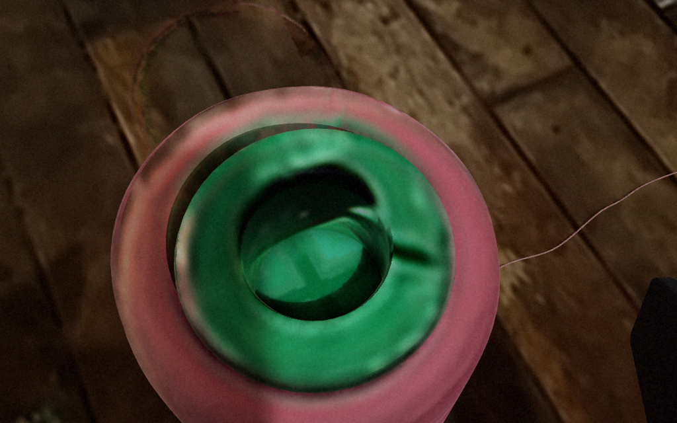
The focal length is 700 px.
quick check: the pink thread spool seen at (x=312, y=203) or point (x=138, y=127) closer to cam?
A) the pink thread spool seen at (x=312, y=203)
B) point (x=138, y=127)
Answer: A
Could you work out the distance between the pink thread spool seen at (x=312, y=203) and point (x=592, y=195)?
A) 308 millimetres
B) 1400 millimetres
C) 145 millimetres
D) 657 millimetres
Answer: C
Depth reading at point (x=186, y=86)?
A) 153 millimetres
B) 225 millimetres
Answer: B
